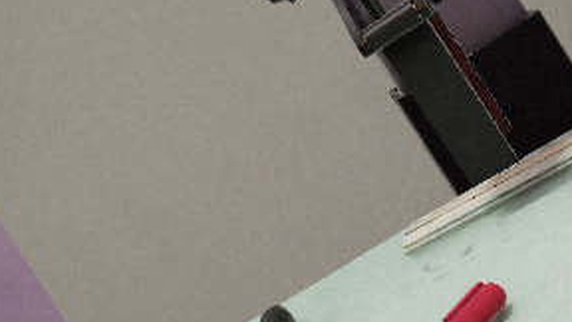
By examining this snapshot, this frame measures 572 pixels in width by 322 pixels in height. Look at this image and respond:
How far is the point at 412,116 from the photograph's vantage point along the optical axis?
2.950 ft

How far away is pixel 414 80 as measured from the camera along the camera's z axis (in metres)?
0.406

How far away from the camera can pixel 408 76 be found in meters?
0.406

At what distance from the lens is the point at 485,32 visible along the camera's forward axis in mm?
887

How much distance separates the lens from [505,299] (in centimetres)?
31.2

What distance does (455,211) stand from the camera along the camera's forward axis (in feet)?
1.479

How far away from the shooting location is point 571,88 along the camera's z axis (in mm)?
881

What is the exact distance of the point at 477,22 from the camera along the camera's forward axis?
886 mm

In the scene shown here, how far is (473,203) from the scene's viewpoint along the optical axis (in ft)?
1.454
